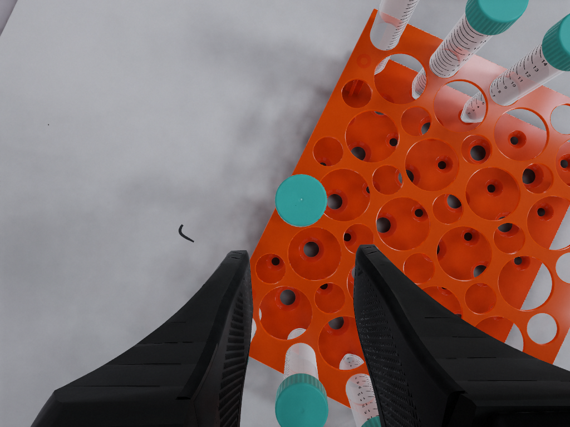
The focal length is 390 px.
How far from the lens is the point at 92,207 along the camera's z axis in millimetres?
281

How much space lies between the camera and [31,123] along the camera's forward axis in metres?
0.285

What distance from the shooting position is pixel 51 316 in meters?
0.278

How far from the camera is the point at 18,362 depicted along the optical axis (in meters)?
0.278

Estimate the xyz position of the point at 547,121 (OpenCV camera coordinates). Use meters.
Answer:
(0.144, -0.051, 0.216)

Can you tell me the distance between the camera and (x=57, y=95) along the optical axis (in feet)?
0.935

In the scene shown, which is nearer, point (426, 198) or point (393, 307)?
point (393, 307)

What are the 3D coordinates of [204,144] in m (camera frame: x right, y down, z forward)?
(-0.057, -0.049, 0.280)

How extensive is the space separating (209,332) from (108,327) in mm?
236

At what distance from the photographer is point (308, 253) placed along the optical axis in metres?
0.275

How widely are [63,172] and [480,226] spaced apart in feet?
0.907

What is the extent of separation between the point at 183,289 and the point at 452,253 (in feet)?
0.608

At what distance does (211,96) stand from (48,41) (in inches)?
4.99

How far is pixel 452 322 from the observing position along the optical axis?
0.077 meters

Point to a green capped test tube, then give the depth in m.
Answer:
[516, 85], 0.195 m

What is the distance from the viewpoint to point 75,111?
11.19 inches

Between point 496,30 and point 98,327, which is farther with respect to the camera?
point 98,327
